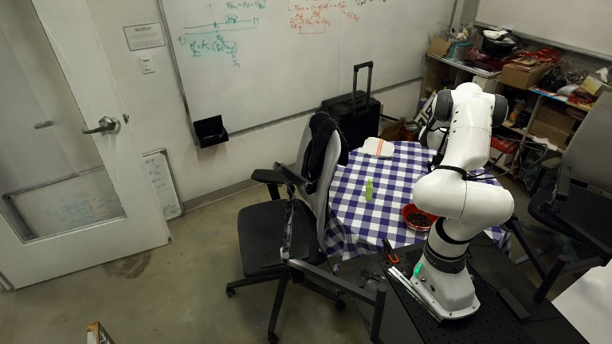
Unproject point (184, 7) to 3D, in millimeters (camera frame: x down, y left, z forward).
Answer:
(-949, 701, 2071)

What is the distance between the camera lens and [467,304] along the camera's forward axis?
1.076 m

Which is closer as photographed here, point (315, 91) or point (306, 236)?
point (306, 236)

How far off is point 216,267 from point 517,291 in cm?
179.0

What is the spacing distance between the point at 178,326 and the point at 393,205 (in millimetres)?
1412

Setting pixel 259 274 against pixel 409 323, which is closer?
pixel 409 323

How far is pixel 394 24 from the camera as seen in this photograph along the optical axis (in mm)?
2915

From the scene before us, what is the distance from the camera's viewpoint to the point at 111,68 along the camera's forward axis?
6.737 feet

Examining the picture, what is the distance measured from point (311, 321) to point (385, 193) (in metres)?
0.879

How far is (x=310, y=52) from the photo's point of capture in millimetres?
2651

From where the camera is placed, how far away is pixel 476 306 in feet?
3.566

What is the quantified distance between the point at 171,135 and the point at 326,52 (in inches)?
50.63

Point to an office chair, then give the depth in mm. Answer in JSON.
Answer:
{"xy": [254, 237], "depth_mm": 1950}

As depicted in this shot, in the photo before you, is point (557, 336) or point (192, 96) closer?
point (557, 336)

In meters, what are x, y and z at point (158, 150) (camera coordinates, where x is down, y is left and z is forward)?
(-0.143, 0.998, 2.438)

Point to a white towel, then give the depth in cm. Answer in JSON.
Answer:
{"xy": [377, 148], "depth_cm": 211.2}

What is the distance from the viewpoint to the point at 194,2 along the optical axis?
2.085 meters

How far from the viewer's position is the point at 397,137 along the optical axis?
3.120 m

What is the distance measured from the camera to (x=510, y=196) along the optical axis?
92.9 centimetres

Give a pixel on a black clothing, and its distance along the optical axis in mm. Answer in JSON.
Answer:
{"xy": [323, 120], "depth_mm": 1707}
